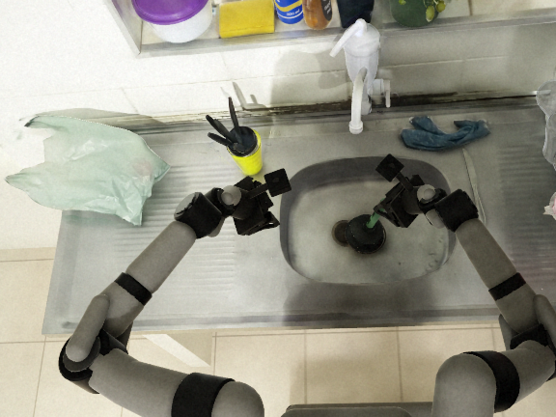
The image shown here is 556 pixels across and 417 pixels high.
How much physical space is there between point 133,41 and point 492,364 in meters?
0.926

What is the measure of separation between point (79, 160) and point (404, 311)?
2.637ft

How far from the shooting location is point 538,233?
4.520 ft

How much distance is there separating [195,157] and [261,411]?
84.5 cm

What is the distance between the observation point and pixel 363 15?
4.168 feet

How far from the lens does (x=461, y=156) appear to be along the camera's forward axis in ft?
4.844

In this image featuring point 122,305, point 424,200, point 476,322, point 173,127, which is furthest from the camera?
point 173,127

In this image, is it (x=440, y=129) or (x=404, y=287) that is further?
(x=440, y=129)

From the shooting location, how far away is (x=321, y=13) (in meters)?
1.263

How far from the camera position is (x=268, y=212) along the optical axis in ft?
4.074

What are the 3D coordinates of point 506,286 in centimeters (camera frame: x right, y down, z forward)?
(39.5, 13.4, 109.8)

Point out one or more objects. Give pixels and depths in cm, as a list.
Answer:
- black plunger (362, 235): 149.4 cm
- green plastic bag (74, 156): 148.8 cm
- yellow cup (245, 165): 147.6 cm
- white tap spout (364, 74): 114.6 cm

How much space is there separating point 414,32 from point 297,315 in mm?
636

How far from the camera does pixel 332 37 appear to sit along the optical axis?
1.299 m

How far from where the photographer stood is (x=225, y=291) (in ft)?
4.701

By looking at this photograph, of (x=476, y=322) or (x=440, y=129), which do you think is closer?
(x=476, y=322)

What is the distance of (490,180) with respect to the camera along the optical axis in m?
1.443

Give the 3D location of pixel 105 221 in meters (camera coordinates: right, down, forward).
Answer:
(-0.411, 0.031, 1.548)
